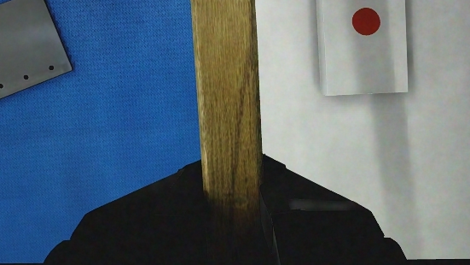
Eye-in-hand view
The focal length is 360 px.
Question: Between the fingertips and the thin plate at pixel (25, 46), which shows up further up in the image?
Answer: The thin plate at pixel (25, 46) is further up in the image.

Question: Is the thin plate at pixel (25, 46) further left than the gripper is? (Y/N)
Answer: Y.

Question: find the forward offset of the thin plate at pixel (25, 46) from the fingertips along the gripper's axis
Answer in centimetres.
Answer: 11.7 centimeters more.

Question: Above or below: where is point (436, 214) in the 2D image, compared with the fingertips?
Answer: Point (436, 214) appears below the fingertips in the 2D image.

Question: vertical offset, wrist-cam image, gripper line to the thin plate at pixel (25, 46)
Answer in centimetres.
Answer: Roughly 1.3 centimeters up.

